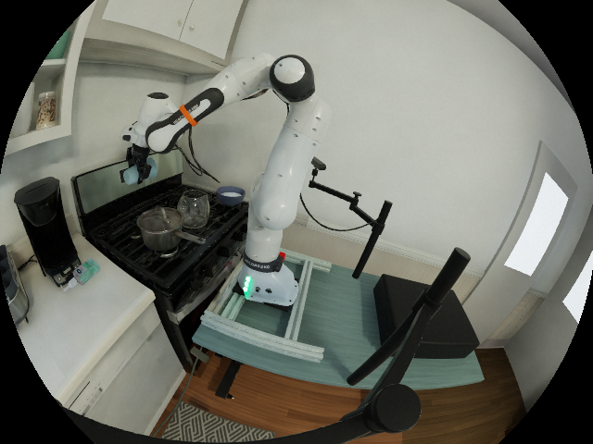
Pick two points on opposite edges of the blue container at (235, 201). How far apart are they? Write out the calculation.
Physical size ≈ 15.3 cm
Edges: (216, 195), (244, 195)
Apparent size = 244 − 216 = 28 px
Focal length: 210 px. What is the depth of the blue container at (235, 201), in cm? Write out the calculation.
Distance = focal length × physical size / apparent size = 210 × 15.3 / 28 = 114.8 cm
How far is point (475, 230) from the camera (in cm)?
102.1
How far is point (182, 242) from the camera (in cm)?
82.5
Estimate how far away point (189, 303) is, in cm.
66.2
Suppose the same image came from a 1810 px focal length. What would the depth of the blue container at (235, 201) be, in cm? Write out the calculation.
Distance = focal length × physical size / apparent size = 1810 × 15.3 / 28 = 989.0 cm
